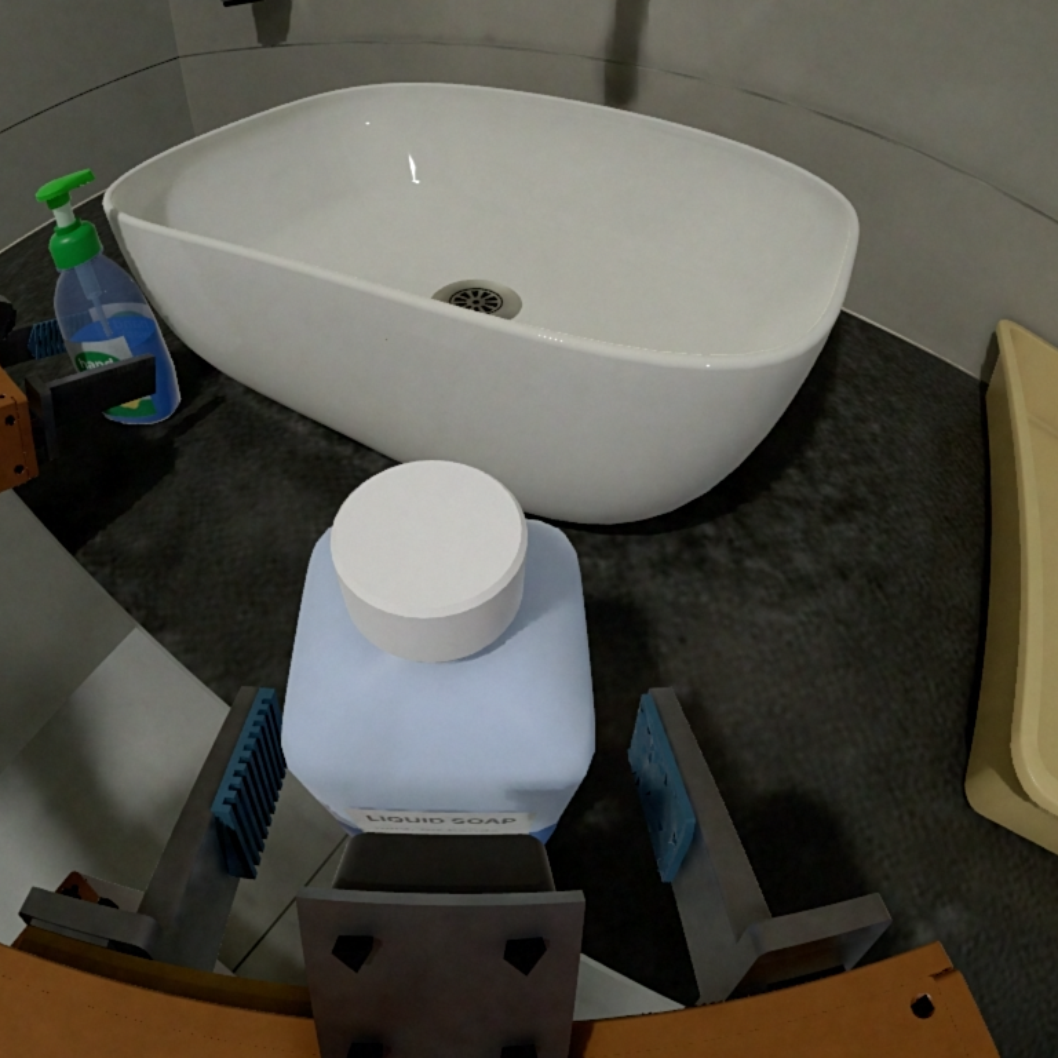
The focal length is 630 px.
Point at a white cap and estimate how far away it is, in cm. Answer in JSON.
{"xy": [430, 565], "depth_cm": 9.9}
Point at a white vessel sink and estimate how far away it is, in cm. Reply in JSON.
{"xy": [437, 307], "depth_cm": 20.4}
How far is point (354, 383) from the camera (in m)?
0.264
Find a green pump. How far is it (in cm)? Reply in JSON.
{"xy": [76, 241], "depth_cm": 26.7}
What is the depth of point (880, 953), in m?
0.174
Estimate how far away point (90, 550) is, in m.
0.306
